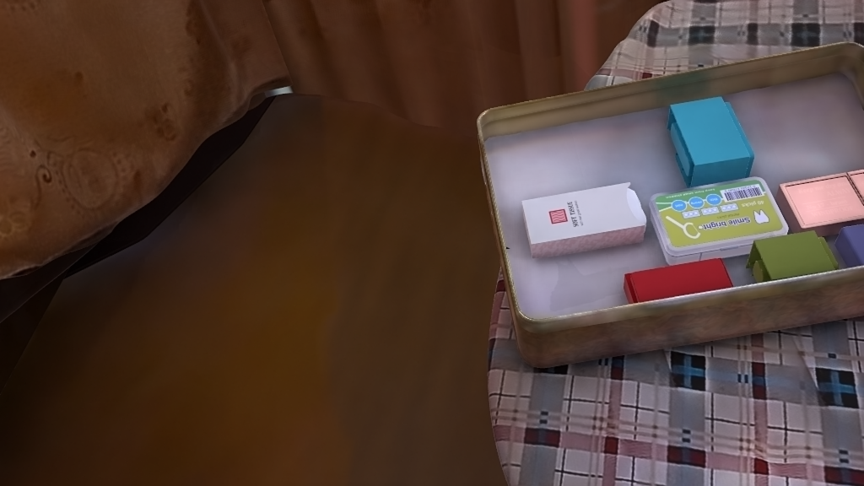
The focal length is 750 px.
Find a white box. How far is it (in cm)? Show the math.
Pixel: (617, 217)
Opposite edges: (526, 230), (642, 210)
Apparent size = √((642 - 526)² + (230 - 210)²) = 118 px
Physical size ≈ 8.3 cm
Distance from the camera = focal length · physical size / apparent size = 750 · 8.3 / 118 = 52.8 cm
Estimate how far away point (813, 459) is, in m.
0.433
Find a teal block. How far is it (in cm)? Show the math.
Pixel: (716, 158)
Opposite edges: (675, 147), (744, 135)
Apparent size = √((744 - 675)² + (147 - 135)²) = 70 px
Physical size ≈ 4.9 cm
Distance from the camera = focal length · physical size / apparent size = 750 · 4.9 / 70 = 52.5 cm
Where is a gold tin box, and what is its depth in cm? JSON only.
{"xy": [741, 302], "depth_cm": 45.1}
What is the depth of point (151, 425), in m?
1.178
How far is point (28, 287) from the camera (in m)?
1.260
